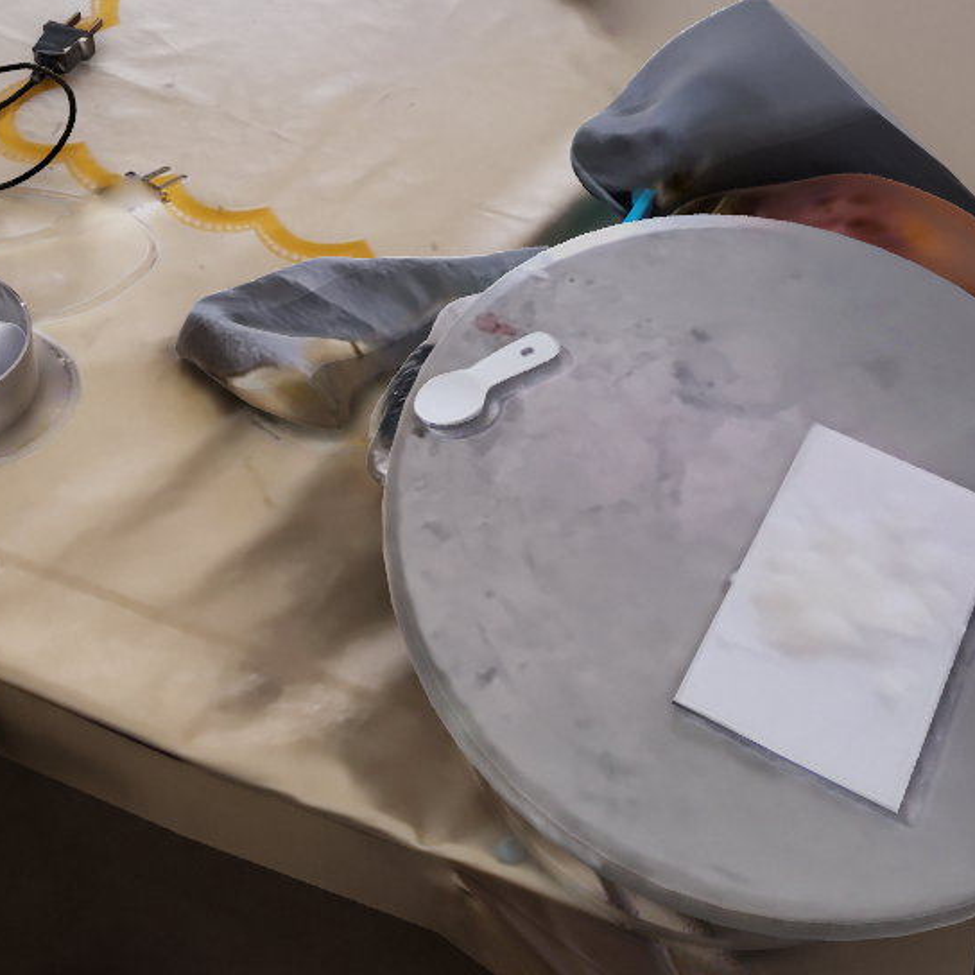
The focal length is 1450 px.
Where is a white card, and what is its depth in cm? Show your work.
Pixel: (841, 554)
Opposite edges: (745, 558), (953, 662)
Apparent size = sqrt((953 - 745)^2 + (662 - 558)^2) = 233 px
Actual size: about 9.1 cm
Distance = focal length * actual size / apparent size = 1450 * 9.1 / 233 = 56.6 cm
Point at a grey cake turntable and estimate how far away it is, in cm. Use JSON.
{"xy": [556, 531], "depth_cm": 59.1}
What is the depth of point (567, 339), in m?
0.65
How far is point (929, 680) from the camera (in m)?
0.57
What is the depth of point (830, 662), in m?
0.57
